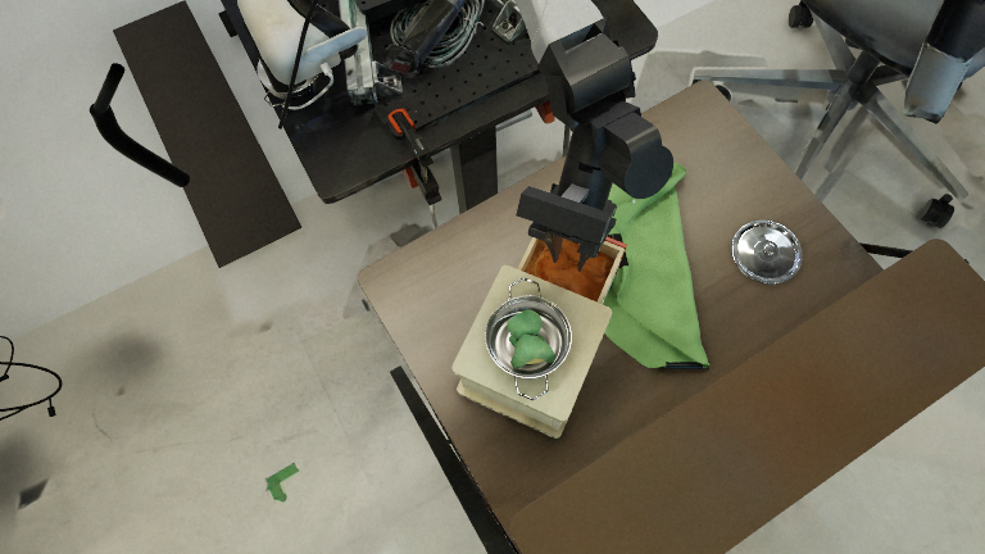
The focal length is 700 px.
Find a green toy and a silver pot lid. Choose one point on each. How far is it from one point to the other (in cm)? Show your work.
Green toy: at (531, 323), depth ~ 80.3 cm
Silver pot lid: at (767, 241), depth ~ 99.0 cm
Offset in the image plane ~ 35.9 cm
Depth offset = 99.0 - 80.3 = 18.7 cm
Total distance = sqrt(offset in the image plane**2 + depth offset**2) = sqrt(35.9**2 + 18.7**2) = 40.5 cm
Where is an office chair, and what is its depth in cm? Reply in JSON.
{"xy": [931, 37], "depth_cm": 119.3}
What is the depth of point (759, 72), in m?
1.812
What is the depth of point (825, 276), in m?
0.972
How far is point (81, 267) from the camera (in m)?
1.798
